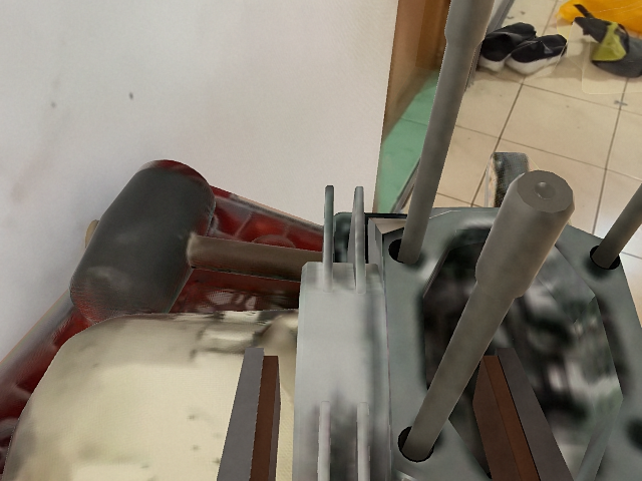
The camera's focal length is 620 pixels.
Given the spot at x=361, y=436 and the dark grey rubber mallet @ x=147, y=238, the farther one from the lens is the dark grey rubber mallet @ x=147, y=238.
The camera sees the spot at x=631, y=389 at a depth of 14.6 centimetres.
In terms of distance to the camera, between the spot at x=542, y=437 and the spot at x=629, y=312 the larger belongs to the spot at x=629, y=312.
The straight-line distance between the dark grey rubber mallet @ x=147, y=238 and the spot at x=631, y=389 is 27.5 centimetres.
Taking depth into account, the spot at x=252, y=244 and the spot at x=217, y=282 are 5.1 centimetres apart.
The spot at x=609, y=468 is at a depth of 13.5 centimetres.
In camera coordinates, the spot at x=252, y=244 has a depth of 38.2 centimetres.
